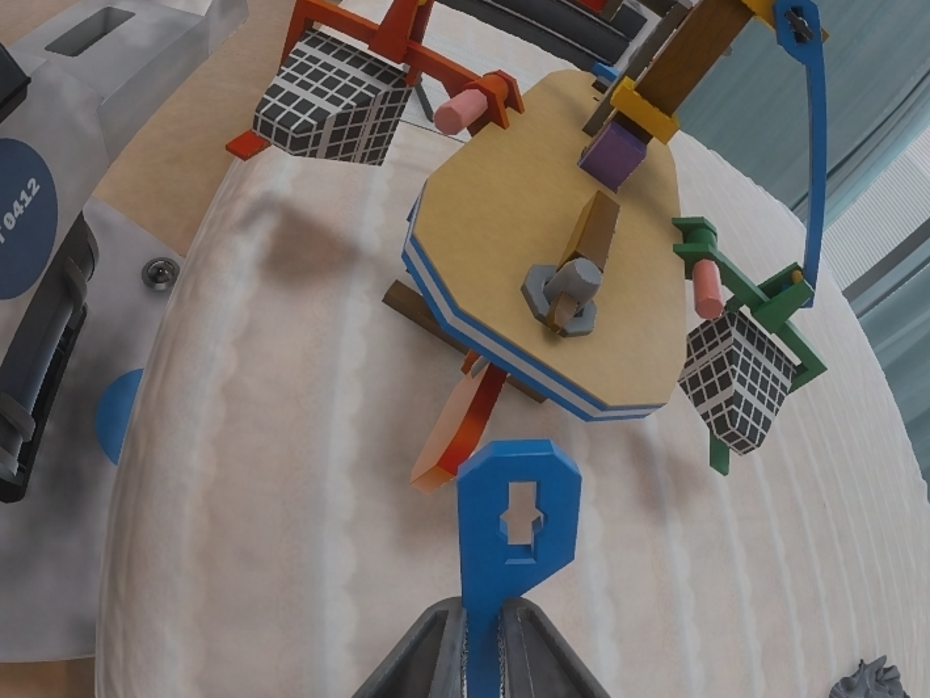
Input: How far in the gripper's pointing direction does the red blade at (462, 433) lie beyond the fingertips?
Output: approximately 5.9 cm
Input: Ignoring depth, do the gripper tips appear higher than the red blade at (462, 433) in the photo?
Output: no
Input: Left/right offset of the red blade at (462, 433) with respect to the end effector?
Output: 0.7 cm to the left
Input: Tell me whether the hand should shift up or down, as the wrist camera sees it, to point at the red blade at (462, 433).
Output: up
